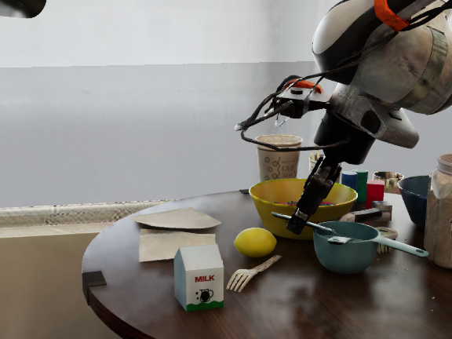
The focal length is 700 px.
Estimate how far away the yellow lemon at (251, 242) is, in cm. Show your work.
True span ≈ 6.4 cm
Edges: (233, 242), (277, 242)
Span in pixels = 277 - 233 = 44 px
Depth = focal length * true span / span in pixels = 700 * 6.4 / 44 = 101.8 cm
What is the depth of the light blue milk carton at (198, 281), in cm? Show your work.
True span ≈ 8.0 cm
Edges: (198, 245), (198, 309)
Span in pixels = 309 - 245 = 64 px
Depth = focal length * true span / span in pixels = 700 * 8.0 / 64 = 87.5 cm
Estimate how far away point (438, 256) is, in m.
0.997
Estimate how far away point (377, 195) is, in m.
1.245
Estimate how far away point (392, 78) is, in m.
0.793
